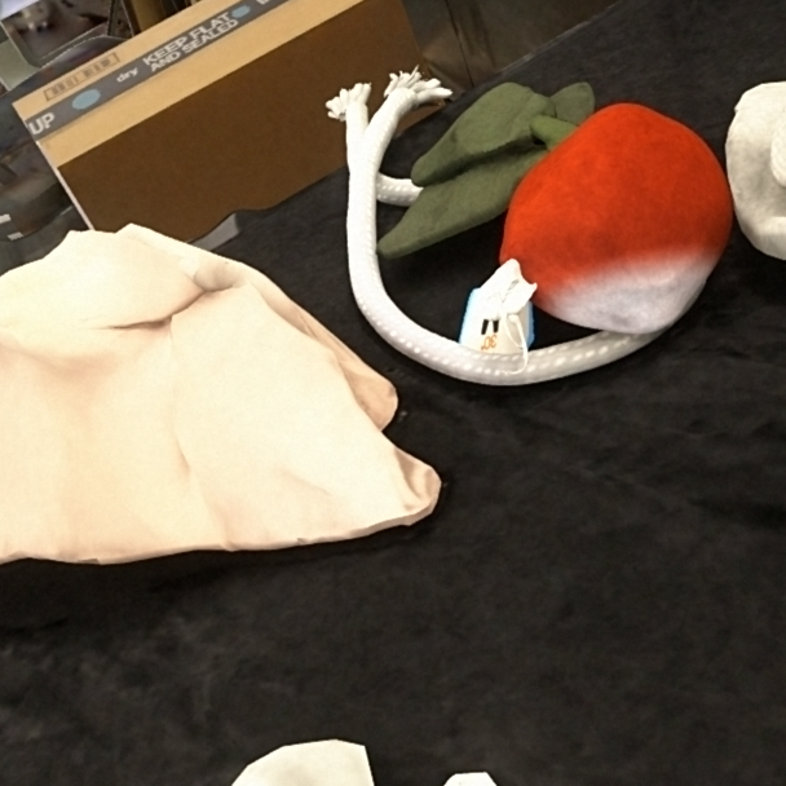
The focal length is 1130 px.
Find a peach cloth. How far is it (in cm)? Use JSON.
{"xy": [171, 427], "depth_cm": 40.3}
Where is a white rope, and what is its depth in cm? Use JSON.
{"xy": [431, 347], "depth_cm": 45.1}
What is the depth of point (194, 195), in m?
1.000
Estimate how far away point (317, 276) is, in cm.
54.5
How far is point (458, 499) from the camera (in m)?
0.402
